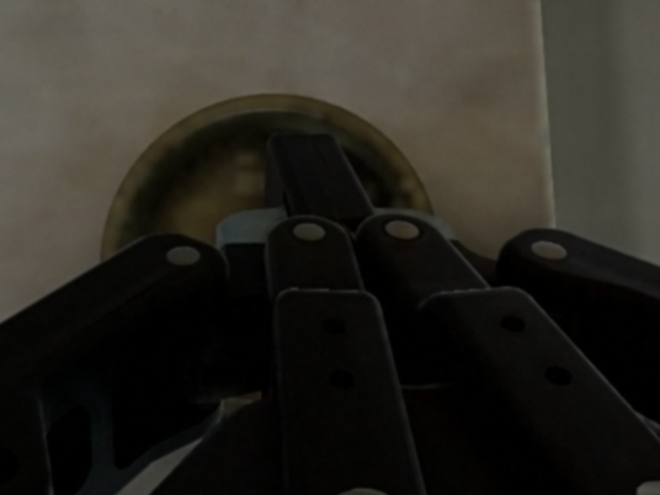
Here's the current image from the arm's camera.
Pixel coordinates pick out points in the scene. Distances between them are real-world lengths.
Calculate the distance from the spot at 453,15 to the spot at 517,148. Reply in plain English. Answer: I'd say 1.1 inches.
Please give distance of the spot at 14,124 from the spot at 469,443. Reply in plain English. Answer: I'd say 4.8 inches.
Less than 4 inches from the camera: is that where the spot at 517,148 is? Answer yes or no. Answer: no
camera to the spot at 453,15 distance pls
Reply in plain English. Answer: I'd estimate 7.0 inches.
